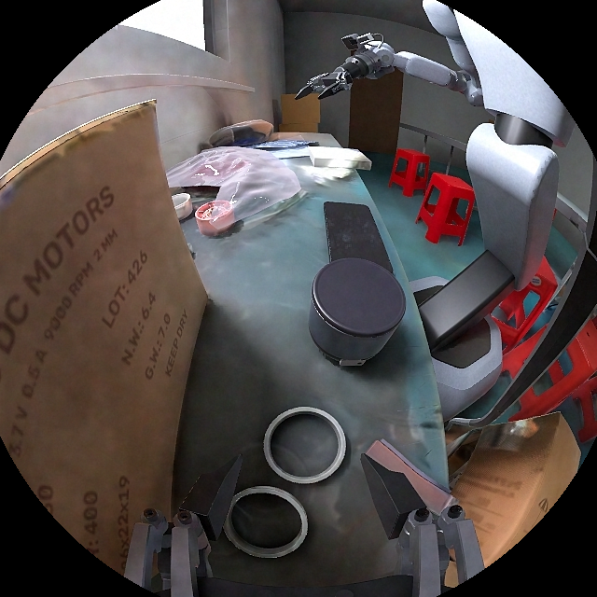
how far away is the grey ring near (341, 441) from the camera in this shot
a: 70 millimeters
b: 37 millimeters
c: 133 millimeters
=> c
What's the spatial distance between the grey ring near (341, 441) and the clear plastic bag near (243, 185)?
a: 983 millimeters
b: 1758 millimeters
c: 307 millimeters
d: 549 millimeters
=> c
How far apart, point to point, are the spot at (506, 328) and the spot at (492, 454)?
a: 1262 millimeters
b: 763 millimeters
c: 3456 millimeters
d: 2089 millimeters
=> b
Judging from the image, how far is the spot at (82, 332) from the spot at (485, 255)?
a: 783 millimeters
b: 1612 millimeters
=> a
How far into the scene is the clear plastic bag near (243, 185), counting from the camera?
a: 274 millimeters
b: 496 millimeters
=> a
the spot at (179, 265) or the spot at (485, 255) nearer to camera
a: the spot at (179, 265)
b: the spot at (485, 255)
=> a
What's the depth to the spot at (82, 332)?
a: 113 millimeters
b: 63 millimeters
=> b
